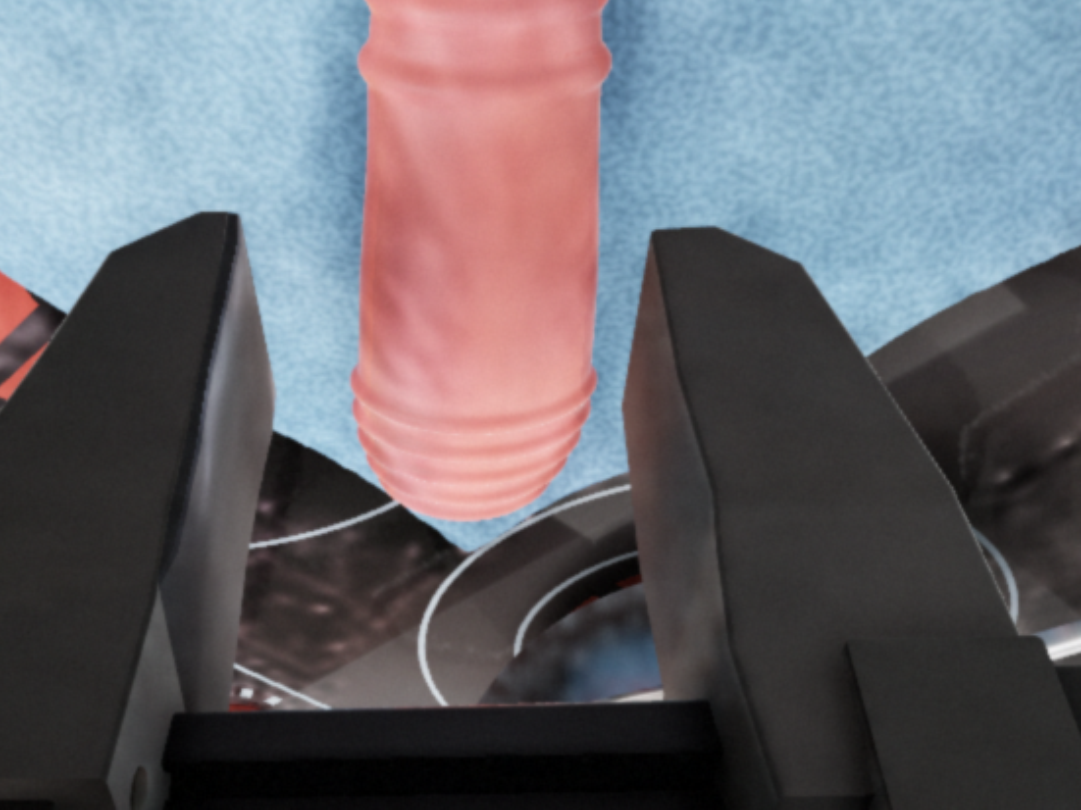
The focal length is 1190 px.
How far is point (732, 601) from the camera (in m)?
0.068
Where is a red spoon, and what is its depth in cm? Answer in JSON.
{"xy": [477, 185], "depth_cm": 9.4}
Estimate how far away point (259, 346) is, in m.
0.098
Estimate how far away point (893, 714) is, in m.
0.061
